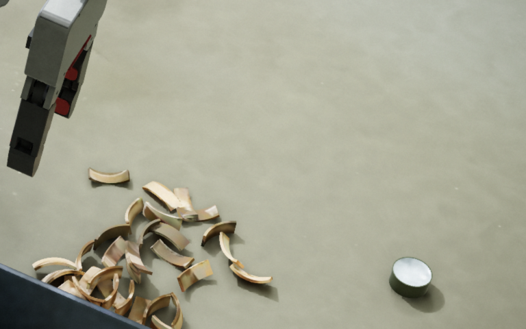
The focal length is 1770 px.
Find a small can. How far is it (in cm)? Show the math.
Position in the image: (407, 285)
Edge pixels: (391, 271), (429, 283)
Apparent size = √((429 − 391)² + (283 − 271)²) = 40 px
Physical size ≈ 5.8 cm
Distance from the camera = focal length × physical size / apparent size = 1770 × 5.8 / 40 = 256.6 cm
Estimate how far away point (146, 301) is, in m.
2.51
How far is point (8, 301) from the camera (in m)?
2.40
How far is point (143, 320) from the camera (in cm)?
247.5
